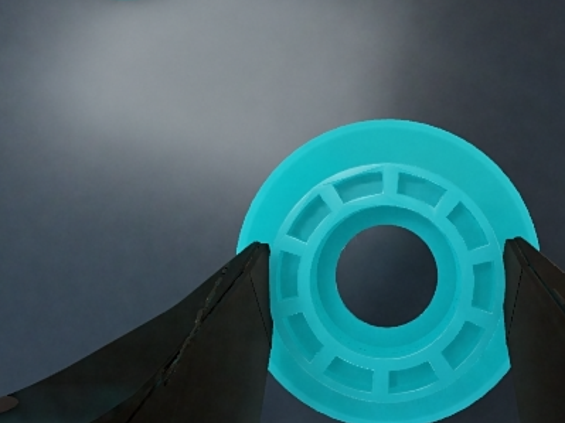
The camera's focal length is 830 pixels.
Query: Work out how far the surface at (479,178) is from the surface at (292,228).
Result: 39 mm
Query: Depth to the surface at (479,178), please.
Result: 161 mm
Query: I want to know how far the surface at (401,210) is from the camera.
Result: 157 mm
